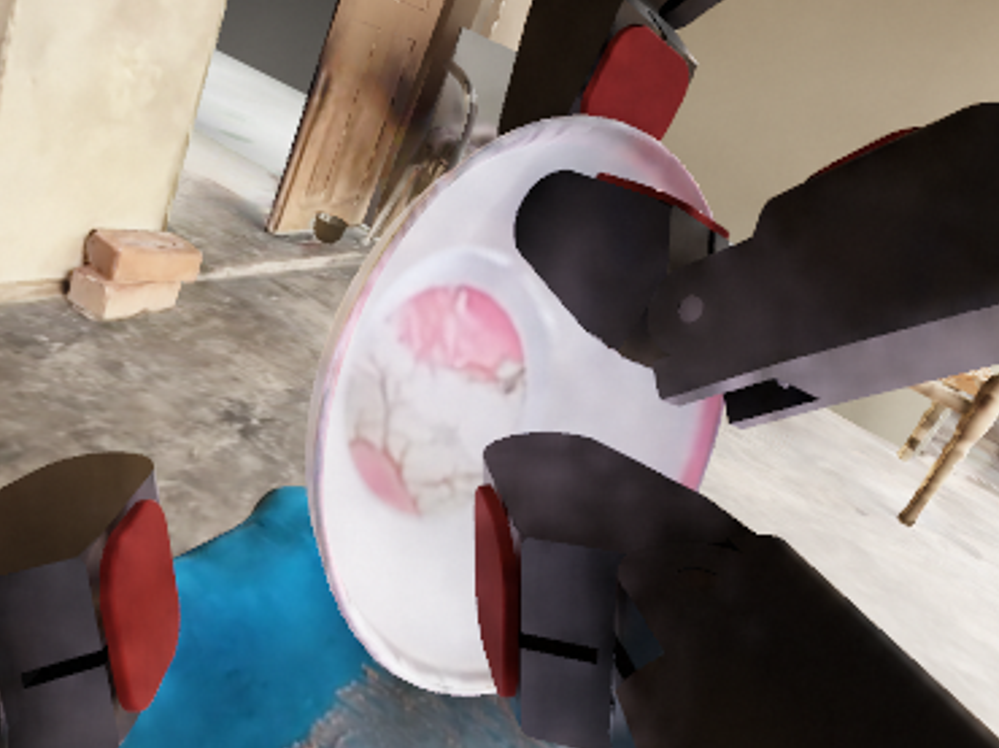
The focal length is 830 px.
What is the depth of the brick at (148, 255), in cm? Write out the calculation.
True size ~ 24.8 cm
Opposite edges: (86, 252), (202, 258)
Size in the image = sqrt((202 - 86)**2 + (258 - 252)**2) = 116 px
Depth = focal length * true size / size in the image = 830 * 24.8 / 116 = 177.4 cm
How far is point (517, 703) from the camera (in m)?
0.143
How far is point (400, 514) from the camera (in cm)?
25.9
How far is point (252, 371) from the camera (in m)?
1.805
